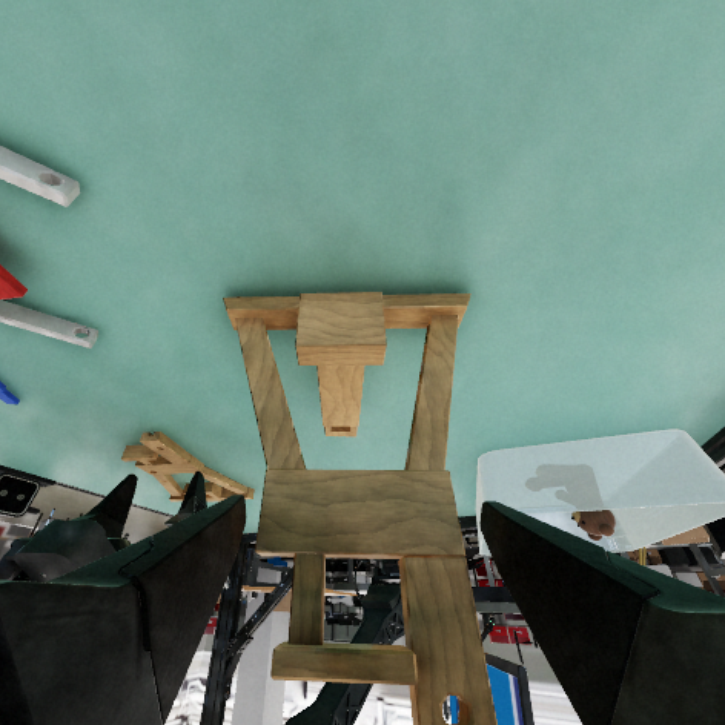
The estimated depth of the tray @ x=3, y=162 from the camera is 10.9 centimeters.
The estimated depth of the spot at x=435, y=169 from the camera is 13.6 centimeters.
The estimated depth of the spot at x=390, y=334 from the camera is 19.7 centimeters.
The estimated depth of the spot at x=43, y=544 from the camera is 17.6 centimeters.
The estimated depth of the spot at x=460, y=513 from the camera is 51.7 centimeters.
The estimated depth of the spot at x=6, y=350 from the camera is 18.4 centimeters.
